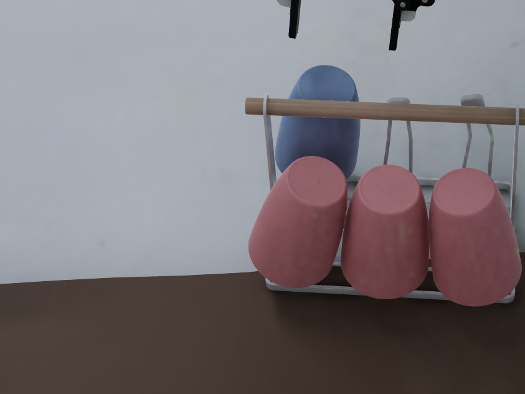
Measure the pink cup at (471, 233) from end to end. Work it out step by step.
True size ~ 12.2 cm
Endpoints: (460, 168), (483, 305)
Size in the image = sqrt((483 - 460)**2 + (305 - 168)**2) = 139 px
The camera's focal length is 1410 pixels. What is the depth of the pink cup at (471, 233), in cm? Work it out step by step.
Distance from the camera = focal length * true size / size in the image = 1410 * 12.2 / 139 = 123.8 cm
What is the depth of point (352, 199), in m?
1.185
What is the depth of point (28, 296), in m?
1.289
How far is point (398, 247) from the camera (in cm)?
117.8
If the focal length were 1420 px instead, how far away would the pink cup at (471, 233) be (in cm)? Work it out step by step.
Distance from the camera = focal length * true size / size in the image = 1420 * 12.2 / 139 = 124.6 cm
